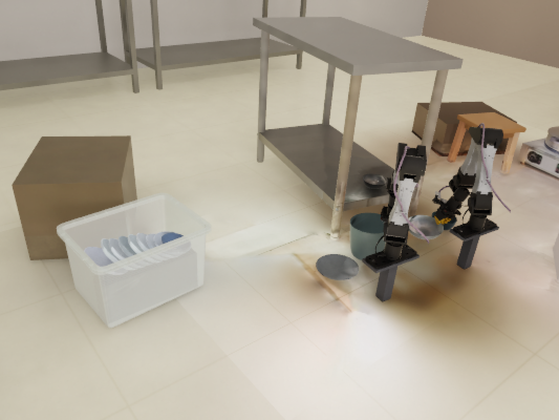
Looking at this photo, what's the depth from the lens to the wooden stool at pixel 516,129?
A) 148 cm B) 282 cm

B

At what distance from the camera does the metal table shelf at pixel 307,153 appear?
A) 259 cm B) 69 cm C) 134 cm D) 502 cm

A

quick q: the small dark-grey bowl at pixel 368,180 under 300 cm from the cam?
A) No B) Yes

B

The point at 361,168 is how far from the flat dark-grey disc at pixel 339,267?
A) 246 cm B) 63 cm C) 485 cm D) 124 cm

B

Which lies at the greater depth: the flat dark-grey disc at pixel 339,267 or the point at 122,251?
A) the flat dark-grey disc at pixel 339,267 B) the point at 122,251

A

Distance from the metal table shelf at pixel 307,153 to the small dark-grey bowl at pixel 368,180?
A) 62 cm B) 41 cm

B

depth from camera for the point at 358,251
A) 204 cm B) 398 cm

A

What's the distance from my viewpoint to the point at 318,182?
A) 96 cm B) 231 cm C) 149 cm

B

